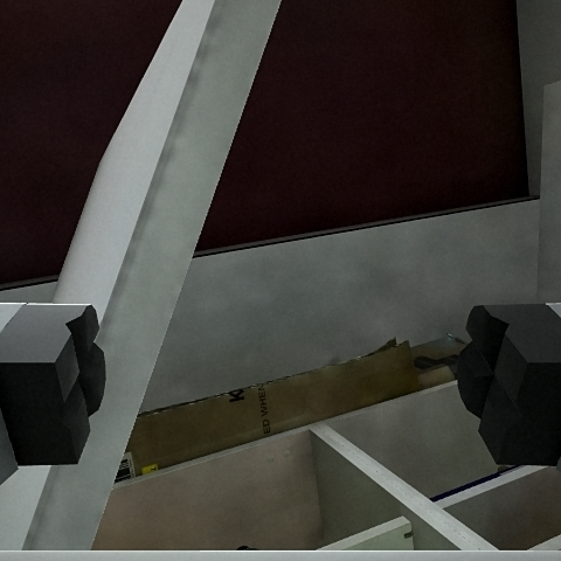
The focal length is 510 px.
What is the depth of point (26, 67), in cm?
128.1
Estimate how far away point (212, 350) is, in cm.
135.6
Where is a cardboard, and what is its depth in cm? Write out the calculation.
Pixel: (240, 421)
Edges: (252, 384), (268, 436)
Size in the image = sqrt((268 - 252)**2 + (436 - 384)**2) = 54 px
Actual size ~ 10.6 cm
Depth = focal length * actual size / size in the image = 510 * 10.6 / 54 = 100.1 cm
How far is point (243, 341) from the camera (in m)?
1.385
